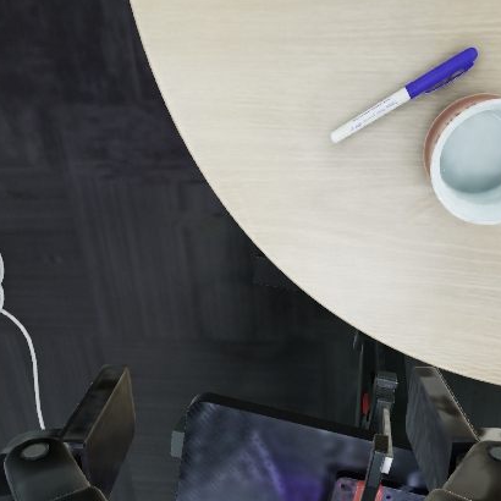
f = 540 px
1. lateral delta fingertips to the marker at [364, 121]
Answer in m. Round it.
Right by 0.08 m
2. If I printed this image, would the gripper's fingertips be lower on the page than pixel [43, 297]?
Yes
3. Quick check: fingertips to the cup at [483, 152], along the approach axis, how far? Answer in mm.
362 mm
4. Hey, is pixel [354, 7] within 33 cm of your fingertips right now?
No
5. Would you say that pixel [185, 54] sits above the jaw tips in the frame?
Yes
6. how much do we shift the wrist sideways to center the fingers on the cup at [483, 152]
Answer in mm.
Right by 186 mm
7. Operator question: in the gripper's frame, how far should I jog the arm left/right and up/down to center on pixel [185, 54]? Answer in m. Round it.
Left by 0.08 m and up by 0.12 m
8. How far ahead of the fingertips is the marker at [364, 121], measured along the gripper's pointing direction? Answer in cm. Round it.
38 cm
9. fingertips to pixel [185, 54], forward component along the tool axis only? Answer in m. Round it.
0.41 m
